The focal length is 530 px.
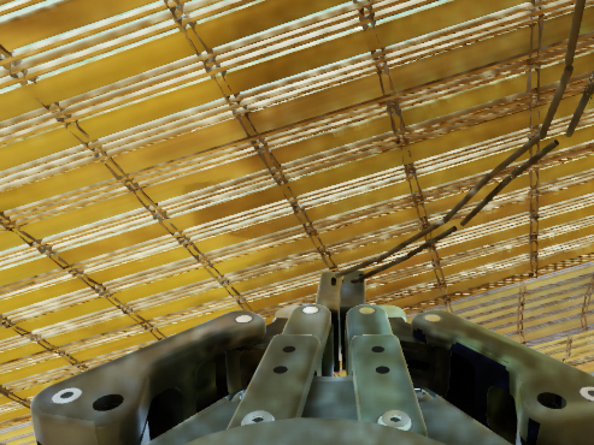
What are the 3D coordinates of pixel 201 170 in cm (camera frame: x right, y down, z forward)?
(-3.5, -2.0, 20.1)

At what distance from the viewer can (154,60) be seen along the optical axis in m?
0.160

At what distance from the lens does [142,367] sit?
0.420ft

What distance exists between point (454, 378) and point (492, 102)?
3.92 inches

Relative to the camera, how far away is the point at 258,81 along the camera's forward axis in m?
0.169

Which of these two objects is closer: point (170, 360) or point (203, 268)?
point (170, 360)

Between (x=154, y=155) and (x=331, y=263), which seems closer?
(x=154, y=155)

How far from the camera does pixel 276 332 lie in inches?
6.08

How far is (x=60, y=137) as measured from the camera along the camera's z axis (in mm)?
182

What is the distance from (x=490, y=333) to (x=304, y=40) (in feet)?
0.330

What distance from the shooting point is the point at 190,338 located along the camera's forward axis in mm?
141

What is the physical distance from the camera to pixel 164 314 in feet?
0.911

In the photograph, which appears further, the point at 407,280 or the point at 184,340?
the point at 407,280

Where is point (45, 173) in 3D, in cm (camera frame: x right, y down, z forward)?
(-8.7, -1.7, 19.5)

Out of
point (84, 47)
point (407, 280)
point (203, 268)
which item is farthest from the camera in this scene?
point (407, 280)

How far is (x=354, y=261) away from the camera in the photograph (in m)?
0.258

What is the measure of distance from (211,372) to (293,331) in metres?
0.027

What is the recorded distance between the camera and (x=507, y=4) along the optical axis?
0.152 m

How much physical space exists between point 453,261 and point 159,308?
5.91 inches

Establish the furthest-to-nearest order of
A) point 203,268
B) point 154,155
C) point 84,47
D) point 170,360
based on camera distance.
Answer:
1. point 203,268
2. point 154,155
3. point 84,47
4. point 170,360

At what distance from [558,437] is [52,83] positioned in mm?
162

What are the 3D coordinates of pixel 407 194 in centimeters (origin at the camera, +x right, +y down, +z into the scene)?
(4.8, -1.2, 22.3)

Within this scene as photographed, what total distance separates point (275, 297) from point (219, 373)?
0.391 feet
